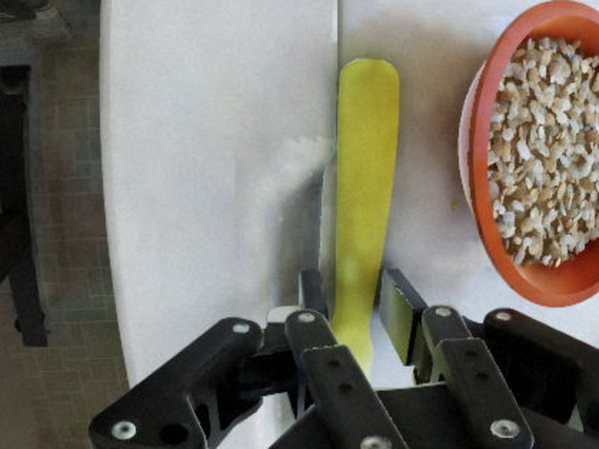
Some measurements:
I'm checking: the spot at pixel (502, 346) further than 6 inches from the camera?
No.

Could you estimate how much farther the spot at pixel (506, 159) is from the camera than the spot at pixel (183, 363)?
1.6 inches.

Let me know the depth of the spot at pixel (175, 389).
3.5 inches.

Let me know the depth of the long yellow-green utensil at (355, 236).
6.2 inches.

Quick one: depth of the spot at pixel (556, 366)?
4.0 inches.

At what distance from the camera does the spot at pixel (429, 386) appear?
3.8 inches.

